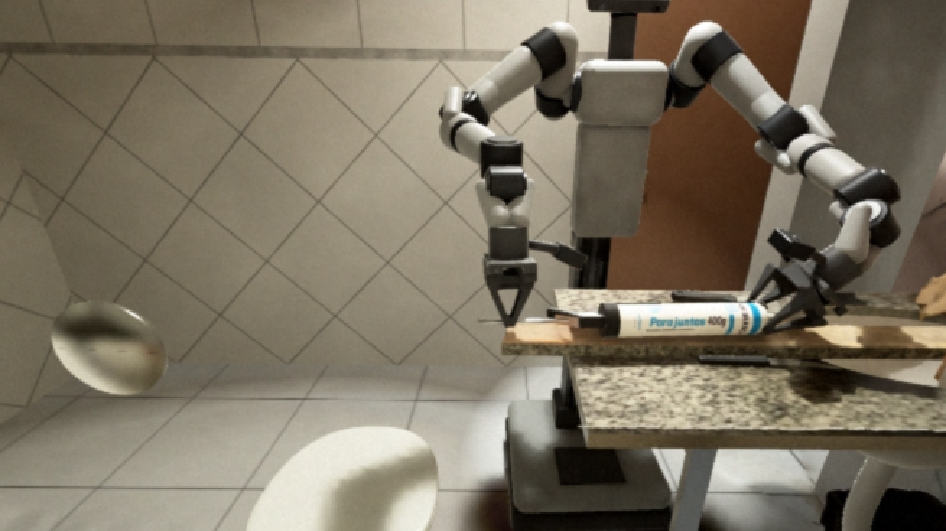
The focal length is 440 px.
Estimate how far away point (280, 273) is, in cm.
207.7
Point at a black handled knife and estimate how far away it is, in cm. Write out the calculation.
Pixel: (719, 358)
Opposite edges: (696, 359), (826, 363)
Apparent size = sqrt((826 - 696)**2 + (363 - 359)**2) = 130 px
Real size ~ 18.5 cm
Distance = focal length * real size / apparent size = 440 * 18.5 / 130 = 62.6 cm
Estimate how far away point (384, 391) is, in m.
2.061
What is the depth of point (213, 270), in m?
2.071
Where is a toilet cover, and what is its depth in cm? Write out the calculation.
Pixel: (373, 498)
Opposite edges: (254, 505), (434, 505)
Apparent size = 434 - 254 = 180 px
Real size ~ 39.4 cm
Distance = focal length * real size / apparent size = 440 * 39.4 / 180 = 96.3 cm
